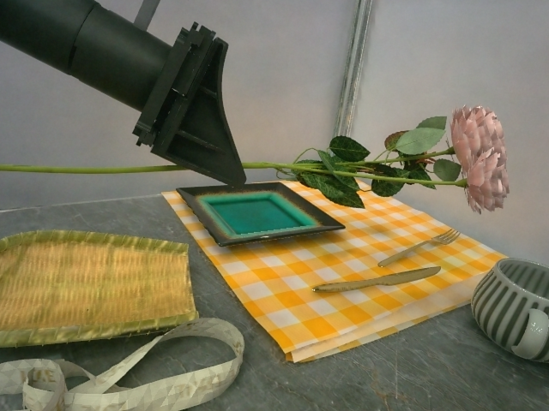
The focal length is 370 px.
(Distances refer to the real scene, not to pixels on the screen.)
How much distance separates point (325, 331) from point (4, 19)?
357 mm

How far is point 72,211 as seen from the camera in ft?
1.811

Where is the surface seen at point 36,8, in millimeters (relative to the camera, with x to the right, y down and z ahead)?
(-152, -126, 234)

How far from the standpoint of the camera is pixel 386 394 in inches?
12.38

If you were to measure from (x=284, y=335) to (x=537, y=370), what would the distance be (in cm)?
25.5

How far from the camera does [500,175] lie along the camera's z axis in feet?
0.964

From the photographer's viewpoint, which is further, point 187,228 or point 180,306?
point 187,228

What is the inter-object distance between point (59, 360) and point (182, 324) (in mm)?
96

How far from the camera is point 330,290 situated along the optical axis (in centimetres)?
43.3

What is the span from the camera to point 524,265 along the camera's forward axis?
421mm

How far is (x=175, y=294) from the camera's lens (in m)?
0.386

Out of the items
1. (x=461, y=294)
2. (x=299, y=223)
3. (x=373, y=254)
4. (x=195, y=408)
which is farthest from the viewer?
(x=299, y=223)

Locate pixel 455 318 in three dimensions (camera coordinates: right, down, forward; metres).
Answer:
(0.211, 0.131, 0.428)

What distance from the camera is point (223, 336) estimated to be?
1.136 feet

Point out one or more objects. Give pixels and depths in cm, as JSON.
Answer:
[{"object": "yellow woven bamboo scoop", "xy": [35, 264], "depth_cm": 39.3}, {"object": "fork", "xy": [384, 264], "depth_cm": 51.1}, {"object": "gold knife", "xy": [413, 274], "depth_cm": 49.7}, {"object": "green black dish", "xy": [271, 211], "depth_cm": 62.8}, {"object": "white ribbon", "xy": [25, 372], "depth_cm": 27.1}]

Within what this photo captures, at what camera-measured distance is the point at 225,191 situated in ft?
2.144

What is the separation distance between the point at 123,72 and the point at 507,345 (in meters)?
0.429
